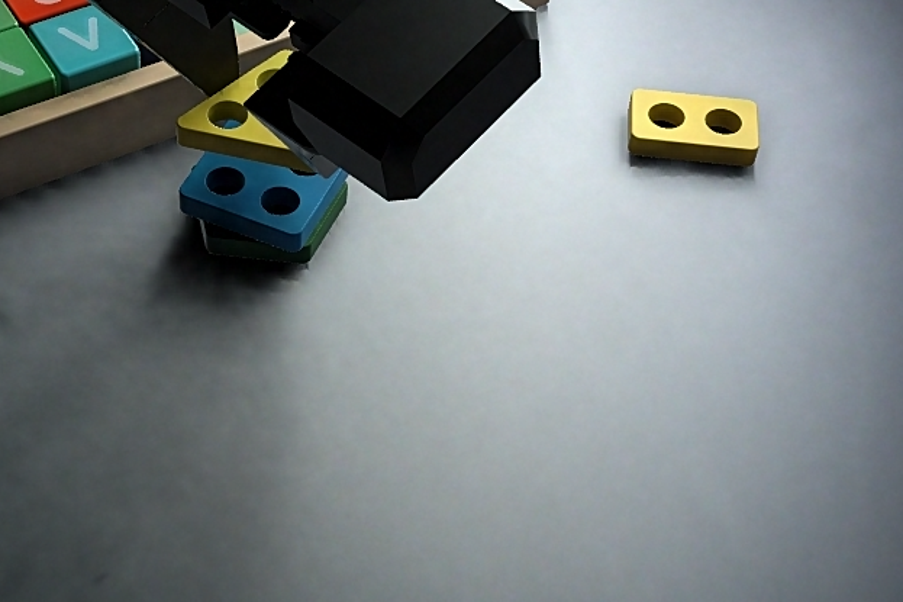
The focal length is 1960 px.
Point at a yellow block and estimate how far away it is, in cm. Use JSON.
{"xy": [745, 125], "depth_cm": 68.7}
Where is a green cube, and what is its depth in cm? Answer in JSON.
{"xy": [12, 70], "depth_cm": 65.0}
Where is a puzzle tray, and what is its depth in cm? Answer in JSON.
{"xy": [86, 113], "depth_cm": 65.2}
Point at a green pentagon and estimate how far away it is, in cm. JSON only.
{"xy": [231, 245], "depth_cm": 64.4}
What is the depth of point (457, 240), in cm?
65.9
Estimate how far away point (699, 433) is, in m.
0.61
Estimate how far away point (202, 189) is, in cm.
64.4
